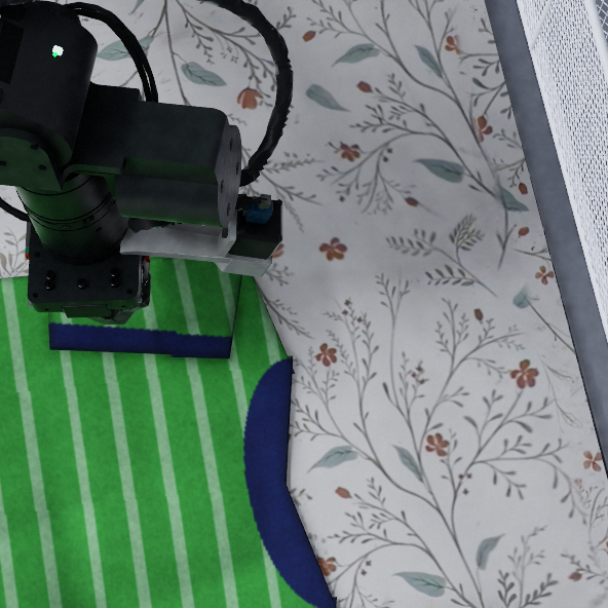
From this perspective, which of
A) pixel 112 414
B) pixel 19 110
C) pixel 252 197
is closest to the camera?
pixel 19 110

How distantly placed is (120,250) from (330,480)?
0.229 metres

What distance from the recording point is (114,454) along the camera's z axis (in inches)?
71.76

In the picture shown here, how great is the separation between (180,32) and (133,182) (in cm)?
36.1

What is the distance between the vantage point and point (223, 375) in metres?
1.854

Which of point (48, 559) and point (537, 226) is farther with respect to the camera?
point (537, 226)

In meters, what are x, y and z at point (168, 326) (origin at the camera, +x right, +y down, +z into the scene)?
(-0.085, 0.014, 1.858)

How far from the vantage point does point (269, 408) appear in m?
1.848

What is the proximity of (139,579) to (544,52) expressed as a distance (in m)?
0.443

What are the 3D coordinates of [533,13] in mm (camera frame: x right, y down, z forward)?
(121, -153, 1564)

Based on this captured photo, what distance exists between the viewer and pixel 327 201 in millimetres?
1919

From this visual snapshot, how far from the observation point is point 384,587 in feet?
5.953

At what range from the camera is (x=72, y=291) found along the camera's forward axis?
1704 millimetres

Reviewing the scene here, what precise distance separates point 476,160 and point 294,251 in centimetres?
14.0

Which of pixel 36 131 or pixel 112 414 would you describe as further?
pixel 112 414

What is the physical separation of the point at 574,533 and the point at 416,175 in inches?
10.29

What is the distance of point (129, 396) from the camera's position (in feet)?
6.035

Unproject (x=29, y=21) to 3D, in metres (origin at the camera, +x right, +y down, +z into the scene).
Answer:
(-0.145, -0.149, 1.562)

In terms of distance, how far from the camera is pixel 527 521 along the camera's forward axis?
184.4 cm

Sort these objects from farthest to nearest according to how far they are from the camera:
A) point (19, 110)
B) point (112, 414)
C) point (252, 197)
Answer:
point (112, 414) → point (252, 197) → point (19, 110)

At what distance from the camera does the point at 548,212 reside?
6.396 feet

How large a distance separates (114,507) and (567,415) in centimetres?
29.5
